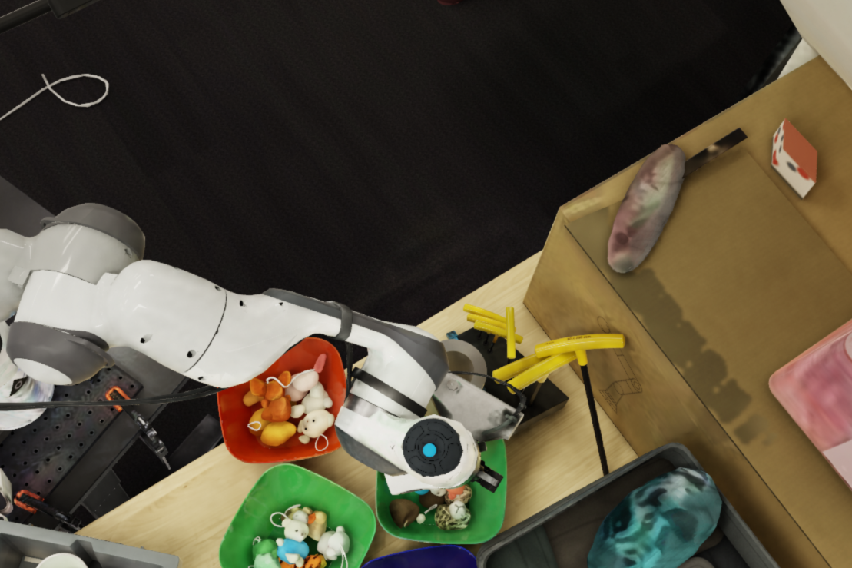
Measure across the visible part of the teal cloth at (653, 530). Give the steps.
Physical span ≈ 10.9 cm
Edge pixels: (626, 496), (680, 564)
Apparent span = √((680 - 626)² + (564 - 496)²) = 87 px
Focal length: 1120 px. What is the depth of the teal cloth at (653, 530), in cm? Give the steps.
Depth = focal length × physical span / apparent span = 1120 × 10.9 / 87 = 140.3 cm
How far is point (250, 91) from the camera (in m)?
3.032
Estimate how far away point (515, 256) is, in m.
2.930
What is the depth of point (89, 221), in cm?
128.1
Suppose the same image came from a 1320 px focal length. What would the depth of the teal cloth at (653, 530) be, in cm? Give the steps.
Depth = focal length × physical span / apparent span = 1320 × 10.9 / 87 = 165.4 cm
